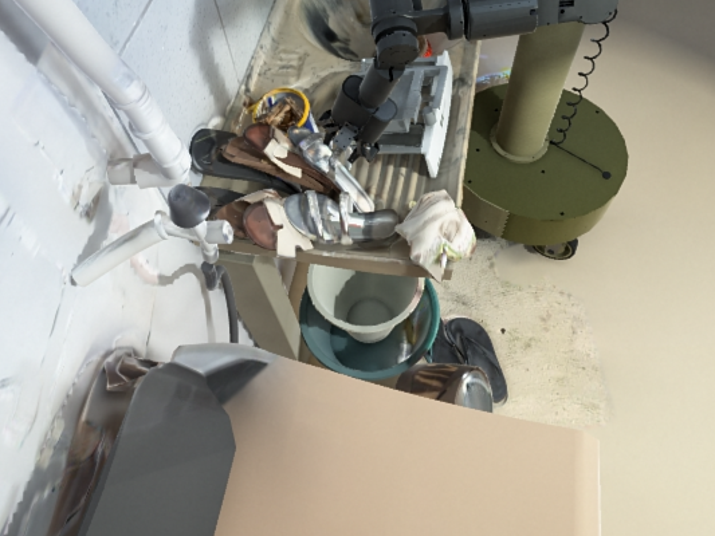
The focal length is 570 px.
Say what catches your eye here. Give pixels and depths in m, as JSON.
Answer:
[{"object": "silver sandal", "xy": [325, 162], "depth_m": 1.138}, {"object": "dark grey hose", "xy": [211, 283], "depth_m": 0.872}, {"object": "white towel", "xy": [433, 219], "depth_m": 1.015}, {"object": "brown sandal", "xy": [263, 220], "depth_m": 1.024}]

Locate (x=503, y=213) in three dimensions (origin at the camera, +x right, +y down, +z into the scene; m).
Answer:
(0.452, -0.168, 1.734)

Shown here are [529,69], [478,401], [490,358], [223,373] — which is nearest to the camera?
[223,373]

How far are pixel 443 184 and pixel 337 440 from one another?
0.577 metres

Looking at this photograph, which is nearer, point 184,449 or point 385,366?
point 184,449

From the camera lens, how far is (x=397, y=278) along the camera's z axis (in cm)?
180.8

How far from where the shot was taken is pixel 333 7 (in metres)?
1.503

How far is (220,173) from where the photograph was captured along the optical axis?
3.522ft

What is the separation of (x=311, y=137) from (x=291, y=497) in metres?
0.648

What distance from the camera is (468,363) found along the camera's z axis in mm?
1827

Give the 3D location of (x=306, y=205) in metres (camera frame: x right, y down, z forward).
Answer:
(-0.096, -0.118, 1.071)

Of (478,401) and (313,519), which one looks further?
(478,401)

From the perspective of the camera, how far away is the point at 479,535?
738 mm

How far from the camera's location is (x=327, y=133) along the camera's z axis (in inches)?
40.93

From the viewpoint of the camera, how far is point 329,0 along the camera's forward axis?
149.1 cm

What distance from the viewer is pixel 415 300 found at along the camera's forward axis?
5.253 ft

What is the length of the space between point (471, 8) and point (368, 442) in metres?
0.599

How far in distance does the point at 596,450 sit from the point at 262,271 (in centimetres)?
73.9
